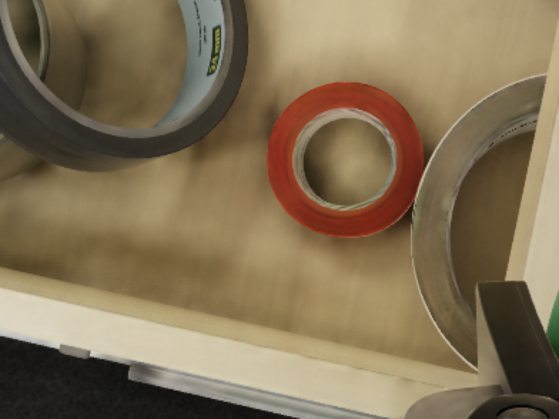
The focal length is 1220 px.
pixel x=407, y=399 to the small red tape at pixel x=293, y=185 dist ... 97 millimeters.
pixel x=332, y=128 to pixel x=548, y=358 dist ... 293 millimeters.
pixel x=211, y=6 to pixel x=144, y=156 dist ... 64 millimeters.
